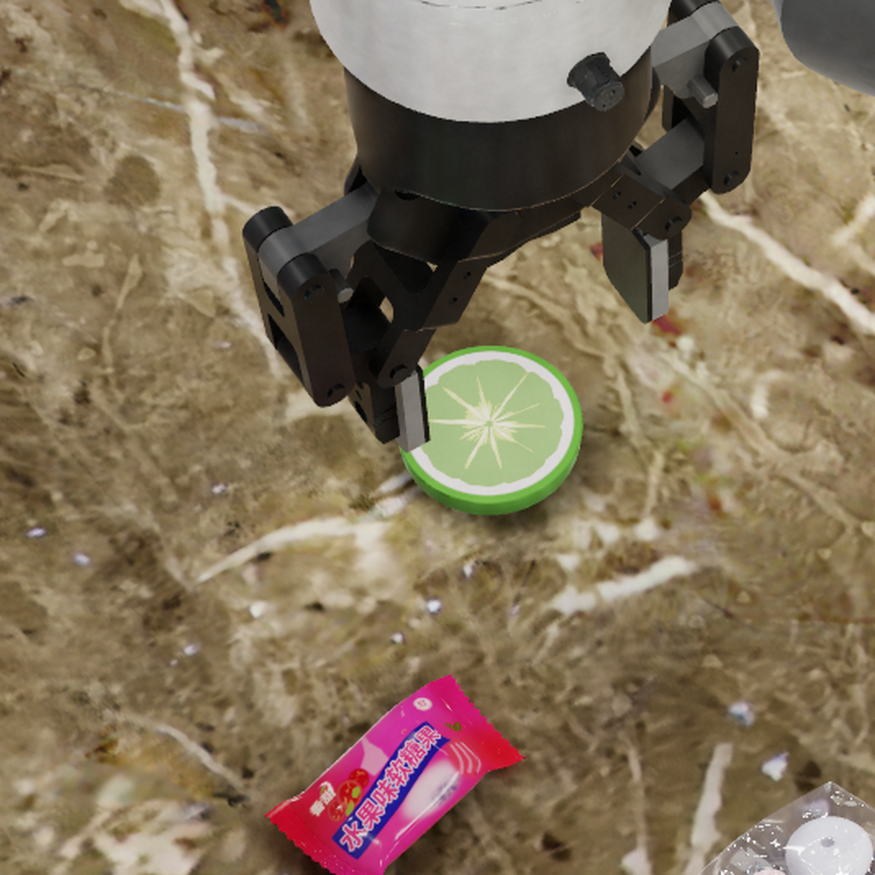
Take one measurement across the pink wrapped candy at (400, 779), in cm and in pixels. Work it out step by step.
Actual span ~ 6.0 cm
Endpoints: (309, 855), (480, 715)
Apparent span = sqrt((480 - 309)**2 + (855 - 715)**2) = 221 px
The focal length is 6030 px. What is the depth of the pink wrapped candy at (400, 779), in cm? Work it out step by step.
Depth = focal length * actual span / apparent span = 6030 * 6.0 / 221 = 163.7 cm
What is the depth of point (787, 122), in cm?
168.2
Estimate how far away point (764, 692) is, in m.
1.586
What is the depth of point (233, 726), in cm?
158.2
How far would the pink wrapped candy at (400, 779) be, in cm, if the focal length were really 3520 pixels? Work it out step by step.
Depth = focal length * actual span / apparent span = 3520 * 6.0 / 221 = 95.6 cm
